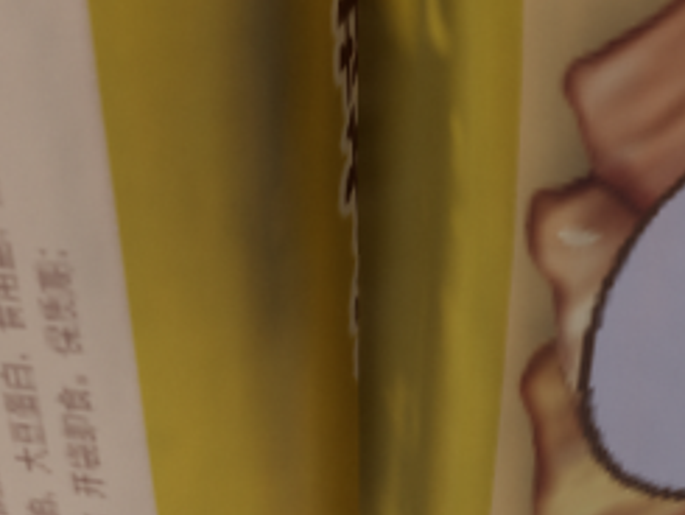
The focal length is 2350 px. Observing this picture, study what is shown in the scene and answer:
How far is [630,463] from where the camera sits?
140mm

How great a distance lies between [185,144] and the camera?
134 millimetres

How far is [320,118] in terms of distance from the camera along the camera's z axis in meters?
0.14

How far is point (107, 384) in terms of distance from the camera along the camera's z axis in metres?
0.15

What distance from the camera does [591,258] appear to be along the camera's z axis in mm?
130

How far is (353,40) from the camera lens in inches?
5.37

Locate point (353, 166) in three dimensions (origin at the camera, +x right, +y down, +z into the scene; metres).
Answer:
(0.001, -0.005, 0.142)

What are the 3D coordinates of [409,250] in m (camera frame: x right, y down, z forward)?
(0.004, 0.000, 0.137)

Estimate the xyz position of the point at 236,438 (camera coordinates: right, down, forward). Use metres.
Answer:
(-0.007, 0.011, 0.148)

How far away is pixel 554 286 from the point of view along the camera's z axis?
0.13m

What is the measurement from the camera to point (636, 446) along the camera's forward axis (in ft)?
0.46

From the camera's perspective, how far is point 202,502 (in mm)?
153
